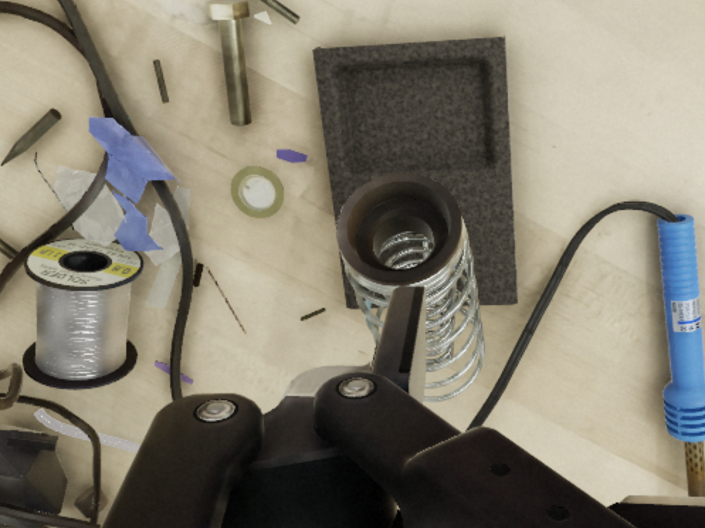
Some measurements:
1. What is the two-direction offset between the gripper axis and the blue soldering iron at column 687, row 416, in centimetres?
right 7 cm; down 15 cm
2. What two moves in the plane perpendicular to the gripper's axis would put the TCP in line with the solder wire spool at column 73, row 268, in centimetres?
left 23 cm; down 8 cm
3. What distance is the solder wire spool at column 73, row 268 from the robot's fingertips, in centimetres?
32 cm
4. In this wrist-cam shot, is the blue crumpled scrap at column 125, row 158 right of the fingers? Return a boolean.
false
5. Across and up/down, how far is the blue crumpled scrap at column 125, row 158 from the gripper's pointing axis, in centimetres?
left 20 cm; down 2 cm
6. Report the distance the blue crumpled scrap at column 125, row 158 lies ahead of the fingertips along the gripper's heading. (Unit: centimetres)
20 cm
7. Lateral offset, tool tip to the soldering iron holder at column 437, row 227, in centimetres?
left 5 cm
